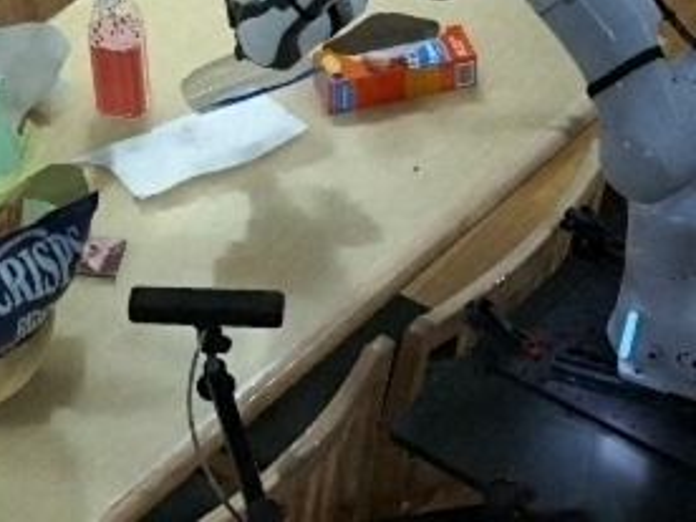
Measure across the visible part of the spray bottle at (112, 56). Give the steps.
True size ~ 8.1 cm
Opposite edges: (90, 59), (148, 53)
Apparent size = sqrt((148 - 90)**2 + (59 - 53)**2) = 58 px
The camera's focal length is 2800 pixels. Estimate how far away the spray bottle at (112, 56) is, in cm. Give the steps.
Depth = focal length * true size / apparent size = 2800 * 8.1 / 58 = 391.0 cm
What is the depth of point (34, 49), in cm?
376.7
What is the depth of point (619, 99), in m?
3.076
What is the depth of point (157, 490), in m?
3.413
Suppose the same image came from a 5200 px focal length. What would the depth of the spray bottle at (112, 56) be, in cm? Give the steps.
Depth = focal length * true size / apparent size = 5200 * 8.1 / 58 = 726.2 cm
